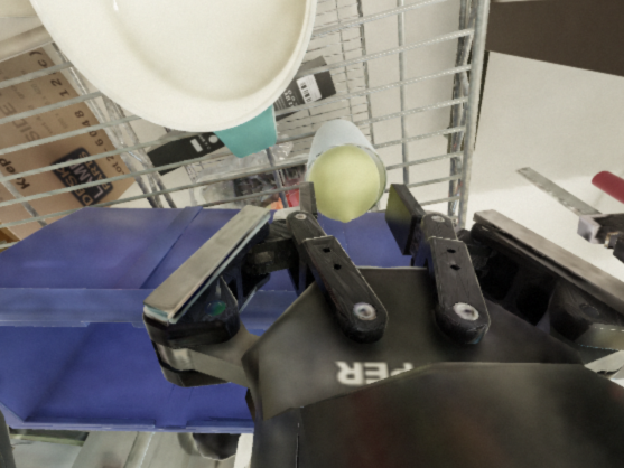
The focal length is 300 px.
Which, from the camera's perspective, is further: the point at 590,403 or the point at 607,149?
the point at 607,149

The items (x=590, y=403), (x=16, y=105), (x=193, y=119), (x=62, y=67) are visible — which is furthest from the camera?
(x=16, y=105)

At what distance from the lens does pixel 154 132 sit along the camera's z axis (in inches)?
36.72

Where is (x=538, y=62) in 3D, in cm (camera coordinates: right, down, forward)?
(59.5, -45.3, 83.3)

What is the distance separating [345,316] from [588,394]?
0.143ft

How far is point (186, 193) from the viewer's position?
1056mm

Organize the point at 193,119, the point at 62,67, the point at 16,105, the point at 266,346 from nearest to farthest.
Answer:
the point at 266,346, the point at 193,119, the point at 62,67, the point at 16,105

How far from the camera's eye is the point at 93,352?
0.848ft

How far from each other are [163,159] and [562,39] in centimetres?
76.8

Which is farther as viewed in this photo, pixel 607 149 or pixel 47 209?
pixel 607 149

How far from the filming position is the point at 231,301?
3.17 inches

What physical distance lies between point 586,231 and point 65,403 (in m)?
0.486

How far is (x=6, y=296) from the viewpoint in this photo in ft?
0.487

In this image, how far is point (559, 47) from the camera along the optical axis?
0.466 metres

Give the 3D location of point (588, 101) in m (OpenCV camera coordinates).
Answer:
(0.777, -0.373, 0.891)

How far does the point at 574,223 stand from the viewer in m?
1.135

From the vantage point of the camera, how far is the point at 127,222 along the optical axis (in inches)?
9.21

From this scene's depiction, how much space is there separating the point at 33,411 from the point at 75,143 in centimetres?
83.6

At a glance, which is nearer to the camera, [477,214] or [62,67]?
[477,214]

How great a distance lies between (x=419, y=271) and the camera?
0.327ft

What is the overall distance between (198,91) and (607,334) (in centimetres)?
23.3

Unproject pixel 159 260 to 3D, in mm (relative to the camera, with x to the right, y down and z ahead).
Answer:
(-96, 17, 186)

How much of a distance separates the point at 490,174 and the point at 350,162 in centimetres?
103.4
